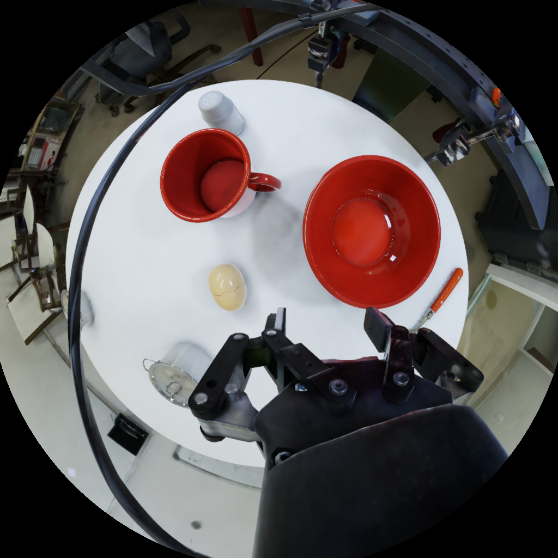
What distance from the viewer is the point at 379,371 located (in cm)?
7.7

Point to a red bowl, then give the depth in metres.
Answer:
[384,264], 0.235 metres

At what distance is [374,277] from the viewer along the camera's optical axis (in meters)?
0.234

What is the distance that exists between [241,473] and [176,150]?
1595 mm

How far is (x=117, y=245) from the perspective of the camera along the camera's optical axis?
0.260 meters

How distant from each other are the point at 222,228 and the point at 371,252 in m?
0.195

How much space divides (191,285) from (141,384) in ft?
1.058

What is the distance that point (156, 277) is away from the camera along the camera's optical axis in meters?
0.270

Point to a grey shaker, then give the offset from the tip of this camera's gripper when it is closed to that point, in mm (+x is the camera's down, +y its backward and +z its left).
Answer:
(226, 111), offset (-207, 9, 94)

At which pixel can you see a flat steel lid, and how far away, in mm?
(180,382), 239 mm

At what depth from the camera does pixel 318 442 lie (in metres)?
0.047

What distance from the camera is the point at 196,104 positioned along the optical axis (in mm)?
195

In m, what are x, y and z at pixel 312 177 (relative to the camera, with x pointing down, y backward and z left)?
(-0.123, -0.221, -0.041)

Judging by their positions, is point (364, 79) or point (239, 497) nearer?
point (364, 79)

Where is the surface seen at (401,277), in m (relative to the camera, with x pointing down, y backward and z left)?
(-0.002, -0.214, -0.150)

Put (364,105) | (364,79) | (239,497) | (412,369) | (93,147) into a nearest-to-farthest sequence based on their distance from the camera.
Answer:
(412,369) < (364,79) < (364,105) < (239,497) < (93,147)

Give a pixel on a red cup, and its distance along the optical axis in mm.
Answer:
(220, 159), 215 mm

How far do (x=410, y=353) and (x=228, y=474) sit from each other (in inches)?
58.33

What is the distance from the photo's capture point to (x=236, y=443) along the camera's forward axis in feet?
1.267

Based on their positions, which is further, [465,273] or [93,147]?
[93,147]

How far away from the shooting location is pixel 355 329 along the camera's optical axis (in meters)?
0.273

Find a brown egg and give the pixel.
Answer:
[225, 274]
